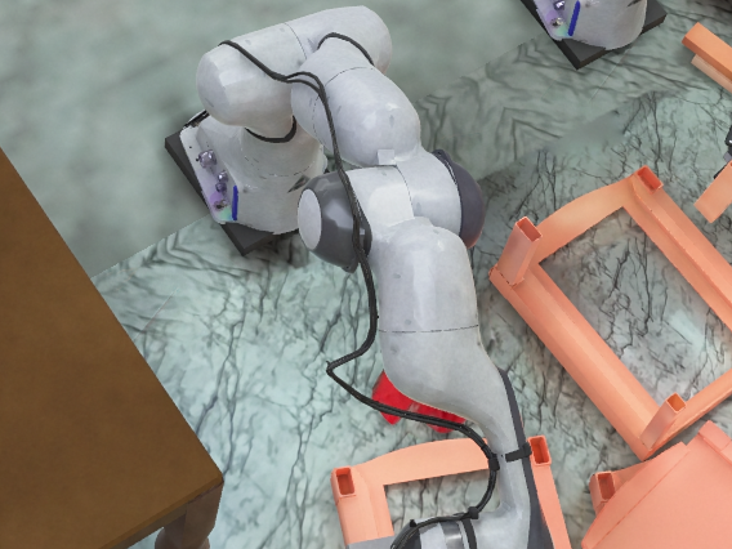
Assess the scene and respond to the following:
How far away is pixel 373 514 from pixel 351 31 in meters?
0.630

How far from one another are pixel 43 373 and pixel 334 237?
363 mm

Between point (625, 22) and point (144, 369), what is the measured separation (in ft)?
3.434

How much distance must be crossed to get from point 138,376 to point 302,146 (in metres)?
0.470

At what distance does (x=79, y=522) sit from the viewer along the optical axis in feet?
7.095

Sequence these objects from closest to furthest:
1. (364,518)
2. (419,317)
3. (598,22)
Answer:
(419,317), (364,518), (598,22)

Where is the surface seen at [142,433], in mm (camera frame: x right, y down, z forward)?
(-249, 177, 2216)

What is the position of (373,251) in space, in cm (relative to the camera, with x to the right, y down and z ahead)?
(0.8, -2.5, 218.9)

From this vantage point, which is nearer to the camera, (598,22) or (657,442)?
(657,442)

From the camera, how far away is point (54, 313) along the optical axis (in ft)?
7.427

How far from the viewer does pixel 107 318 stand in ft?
7.446

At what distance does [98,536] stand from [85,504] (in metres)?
0.039

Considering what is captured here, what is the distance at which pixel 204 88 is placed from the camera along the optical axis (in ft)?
7.999

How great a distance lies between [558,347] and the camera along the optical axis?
8.969 feet

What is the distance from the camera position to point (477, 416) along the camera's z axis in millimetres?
2175

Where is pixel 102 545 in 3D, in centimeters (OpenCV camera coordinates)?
(-28.4, 29.3, 215.5)

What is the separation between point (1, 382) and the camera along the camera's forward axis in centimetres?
222.0

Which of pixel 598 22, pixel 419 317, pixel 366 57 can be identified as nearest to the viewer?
pixel 419 317

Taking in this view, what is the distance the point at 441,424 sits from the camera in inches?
87.42

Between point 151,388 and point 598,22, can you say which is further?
point 598,22

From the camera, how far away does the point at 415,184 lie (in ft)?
7.288

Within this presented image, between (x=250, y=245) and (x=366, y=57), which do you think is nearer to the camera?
(x=366, y=57)

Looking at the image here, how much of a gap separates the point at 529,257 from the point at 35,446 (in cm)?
79.2
